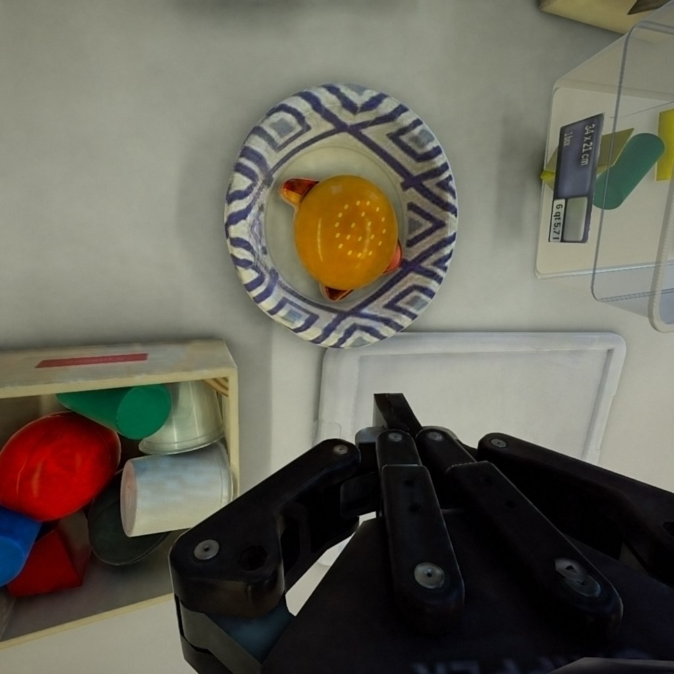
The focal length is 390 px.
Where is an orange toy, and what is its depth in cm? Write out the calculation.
Pixel: (332, 241)
Edges: (345, 174), (345, 290)
Apparent size = 290 − 174 = 116 px
Real size ≈ 7.0 cm
Distance = focal length × real size / apparent size = 390 × 7.0 / 116 = 23.5 cm
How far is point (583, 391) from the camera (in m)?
0.402
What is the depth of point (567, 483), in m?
0.104
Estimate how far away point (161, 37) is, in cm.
20.3
